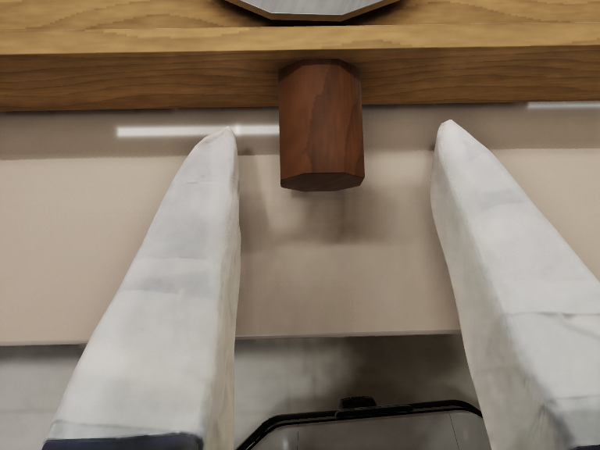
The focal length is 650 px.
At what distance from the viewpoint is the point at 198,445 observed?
0.228 ft

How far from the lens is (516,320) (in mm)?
82

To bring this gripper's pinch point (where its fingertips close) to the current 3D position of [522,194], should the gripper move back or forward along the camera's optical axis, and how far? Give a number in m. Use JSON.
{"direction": "back", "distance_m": 0.022}

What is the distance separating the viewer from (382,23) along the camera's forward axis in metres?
0.146

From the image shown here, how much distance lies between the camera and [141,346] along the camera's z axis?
7.9 centimetres

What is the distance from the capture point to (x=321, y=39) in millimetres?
117

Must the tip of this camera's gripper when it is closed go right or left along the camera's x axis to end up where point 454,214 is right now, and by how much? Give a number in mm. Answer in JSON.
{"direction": "right", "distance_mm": 20}

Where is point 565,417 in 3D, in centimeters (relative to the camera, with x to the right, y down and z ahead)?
(2.9, 2.1, 7.0)

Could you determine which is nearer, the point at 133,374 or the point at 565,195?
the point at 133,374

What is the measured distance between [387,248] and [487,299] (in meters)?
0.056

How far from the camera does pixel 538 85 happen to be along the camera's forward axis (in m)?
0.137

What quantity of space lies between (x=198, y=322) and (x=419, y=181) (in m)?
0.079

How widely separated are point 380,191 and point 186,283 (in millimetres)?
69

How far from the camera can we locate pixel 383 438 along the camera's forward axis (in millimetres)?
741

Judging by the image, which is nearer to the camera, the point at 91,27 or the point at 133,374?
the point at 133,374

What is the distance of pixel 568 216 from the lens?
0.146 m

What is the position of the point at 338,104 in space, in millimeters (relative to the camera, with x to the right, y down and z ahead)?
(7, -22, 119)

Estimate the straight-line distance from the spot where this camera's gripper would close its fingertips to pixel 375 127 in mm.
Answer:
26

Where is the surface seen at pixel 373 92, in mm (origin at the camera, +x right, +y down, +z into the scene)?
(16, -29, 139)

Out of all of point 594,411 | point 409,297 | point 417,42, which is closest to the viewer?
point 594,411

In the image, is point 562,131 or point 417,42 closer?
point 417,42

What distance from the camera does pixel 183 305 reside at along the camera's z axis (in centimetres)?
8.5

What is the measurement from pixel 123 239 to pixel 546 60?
95 millimetres

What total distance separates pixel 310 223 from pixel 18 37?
0.069 m

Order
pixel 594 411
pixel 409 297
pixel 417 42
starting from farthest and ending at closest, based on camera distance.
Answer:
1. pixel 409 297
2. pixel 417 42
3. pixel 594 411

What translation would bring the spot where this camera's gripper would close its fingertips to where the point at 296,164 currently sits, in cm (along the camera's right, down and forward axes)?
(-0.6, 0.2, -0.8)

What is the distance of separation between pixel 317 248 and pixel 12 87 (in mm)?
71
